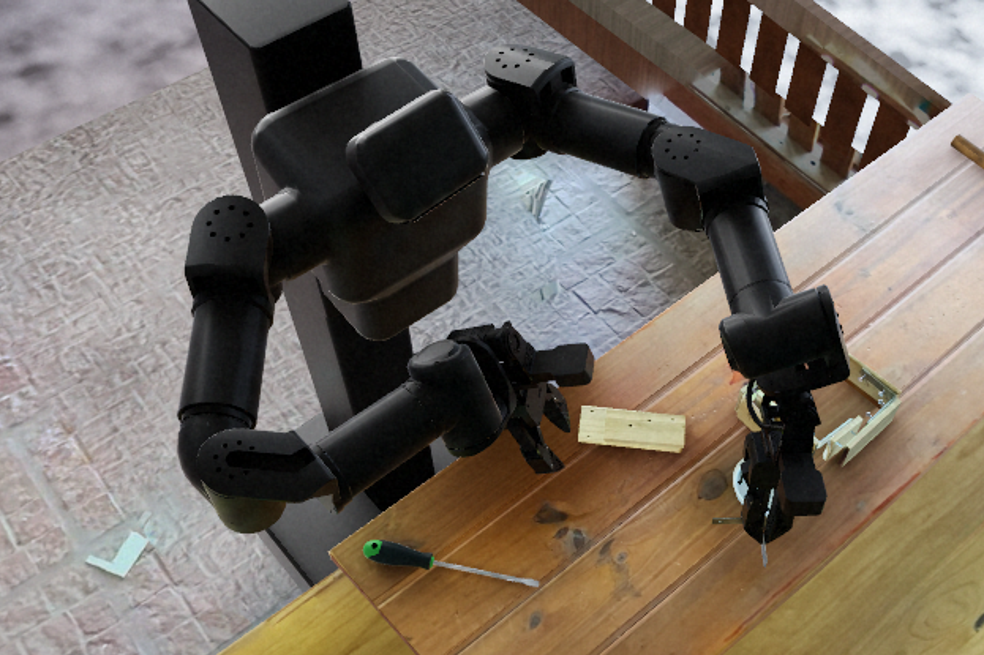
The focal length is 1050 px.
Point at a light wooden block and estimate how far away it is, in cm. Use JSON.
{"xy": [626, 420], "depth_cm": 156.4}
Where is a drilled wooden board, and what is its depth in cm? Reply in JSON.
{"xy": [594, 430], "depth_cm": 156.2}
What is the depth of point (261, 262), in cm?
120.2
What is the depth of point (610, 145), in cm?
135.9
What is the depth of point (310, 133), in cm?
131.1
